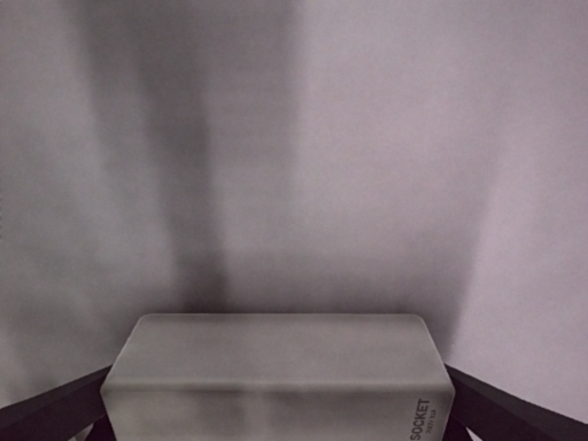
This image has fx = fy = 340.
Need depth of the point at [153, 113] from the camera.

77 mm

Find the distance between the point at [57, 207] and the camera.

87 mm

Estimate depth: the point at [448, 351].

108 mm

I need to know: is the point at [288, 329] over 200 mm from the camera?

No

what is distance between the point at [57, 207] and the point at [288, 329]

69 mm

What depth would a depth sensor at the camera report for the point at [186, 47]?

71 mm

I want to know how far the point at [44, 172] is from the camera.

83 mm

